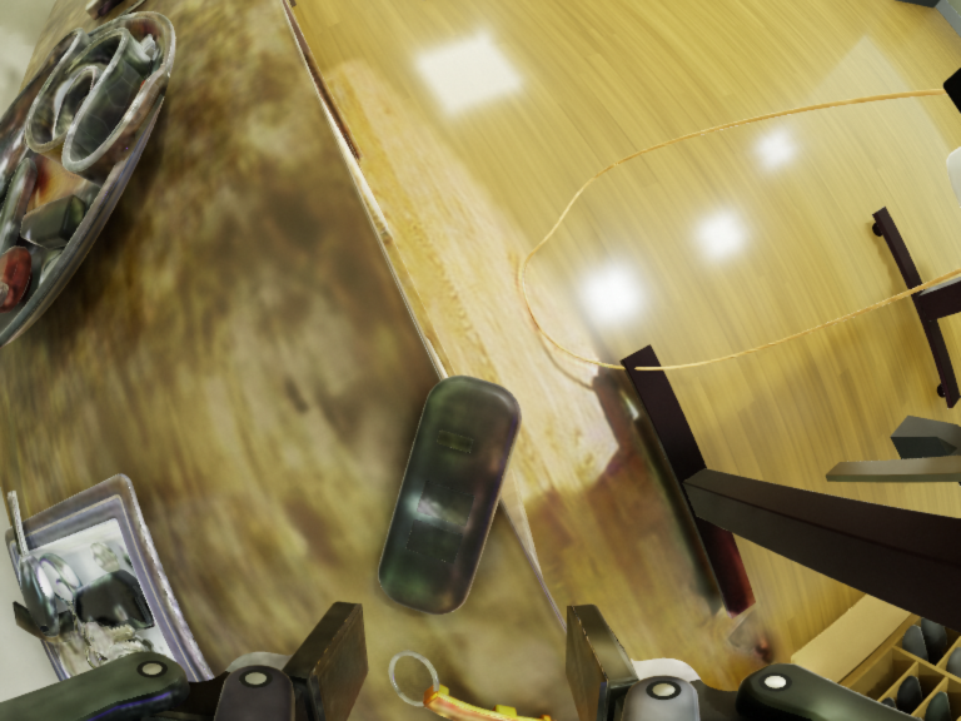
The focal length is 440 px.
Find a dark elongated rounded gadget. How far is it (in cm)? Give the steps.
Position in the image: (441, 555)
Opposite edges: (401, 480), (496, 508)
Size in pixels = √((496 - 401)² + (508 - 480)²) = 99 px
Actual size ≈ 3.6 cm
Depth = focal length · actual size / size in pixels = 440 · 3.6 / 99 = 16.0 cm
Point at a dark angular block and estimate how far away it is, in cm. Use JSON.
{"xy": [48, 222], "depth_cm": 16.7}
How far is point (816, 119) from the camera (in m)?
0.99
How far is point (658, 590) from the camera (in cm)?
84.5
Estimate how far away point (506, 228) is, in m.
0.97
